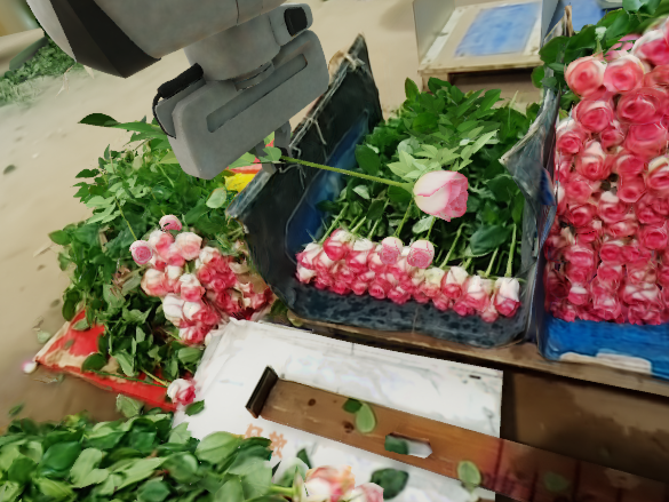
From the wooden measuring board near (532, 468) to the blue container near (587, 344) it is 19 centimeters.
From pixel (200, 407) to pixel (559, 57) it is 83 centimeters.
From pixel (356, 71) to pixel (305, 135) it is 25 centimeters.
